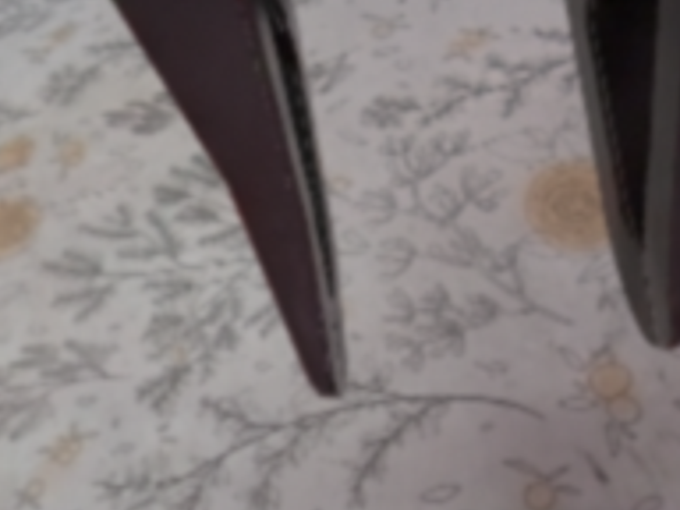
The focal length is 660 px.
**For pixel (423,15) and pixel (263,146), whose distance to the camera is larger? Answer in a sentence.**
Looking at pixel (423,15) and pixel (263,146), the one further back is pixel (423,15).

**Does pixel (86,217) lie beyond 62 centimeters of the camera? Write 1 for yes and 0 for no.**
0

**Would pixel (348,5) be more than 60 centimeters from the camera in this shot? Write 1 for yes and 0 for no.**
0

